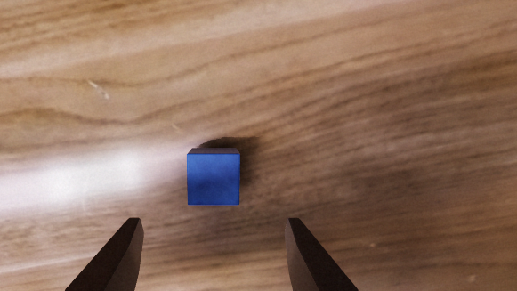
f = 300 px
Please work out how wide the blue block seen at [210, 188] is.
25 millimetres
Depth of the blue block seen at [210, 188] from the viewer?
140 millimetres
